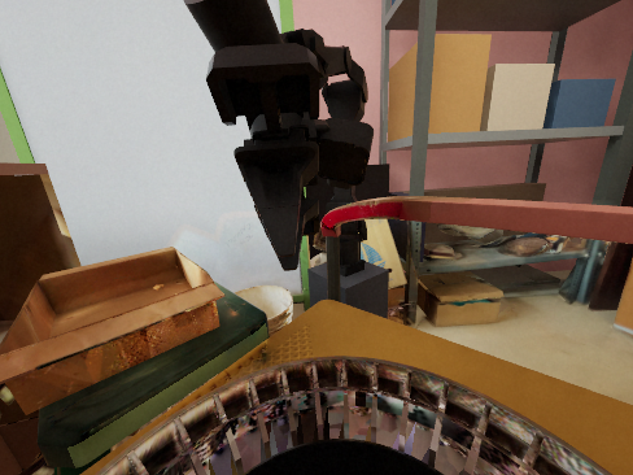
Input: Pixel (273, 174) nearer to the lens than the open cardboard box at (51, 345)?
Output: yes
Input: Let me know the depth of pixel (75, 348). (in centimetres) Number only.
Output: 26.6
Input: Camera-to-small brown carton at (466, 295) range, in centimetres? Number only.
Output: 102.6
Input: Is pixel (214, 331) in front of pixel (0, 51), as seen from the camera?
Output: yes
Input: Are the camera and pixel (288, 347) separated by more than 70 cm?
Output: no
Input: From the camera, how far is pixel (55, 358), in centimetres? Number only.
Output: 25.5
Input: What depth would a depth sensor at the camera report for pixel (263, 66), in centimetres? Number only.
Output: 12.8
